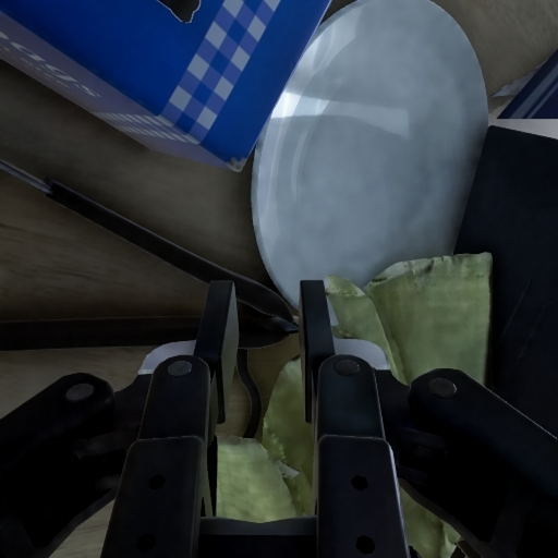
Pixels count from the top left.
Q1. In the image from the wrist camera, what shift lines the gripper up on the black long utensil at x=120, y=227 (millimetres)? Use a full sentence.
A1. In its own frame, the gripper should go toward the black long utensil at x=120, y=227 by 55mm left and 12mm up.

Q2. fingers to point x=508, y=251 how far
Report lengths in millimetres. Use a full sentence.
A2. From the end effector fingertips to point x=508, y=251 it is 184mm.

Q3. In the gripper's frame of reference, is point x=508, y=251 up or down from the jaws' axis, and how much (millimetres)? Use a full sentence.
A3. The up/down offset of point x=508, y=251 from the tool axis, in the end effector's frame, is 35mm down.

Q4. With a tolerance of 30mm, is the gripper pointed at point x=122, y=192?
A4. No

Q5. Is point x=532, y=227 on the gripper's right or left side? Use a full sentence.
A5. Relative to my fingers, point x=532, y=227 is on my right.

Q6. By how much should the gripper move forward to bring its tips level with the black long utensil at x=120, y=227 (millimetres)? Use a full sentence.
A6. Counting only the direction the gripper points, the black long utensil at x=120, y=227 is ahead of the jaw tips by 38mm.

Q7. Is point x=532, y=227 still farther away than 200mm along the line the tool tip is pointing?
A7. No

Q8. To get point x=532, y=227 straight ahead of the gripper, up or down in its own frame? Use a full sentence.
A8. To aim directly at point x=532, y=227, the end effector must shift, in its own frame, down.

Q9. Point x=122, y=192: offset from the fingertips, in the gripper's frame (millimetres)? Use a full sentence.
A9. The TCP reaches point x=122, y=192 after a tool-frame translation of 60mm left, 18mm up and 62mm forward.

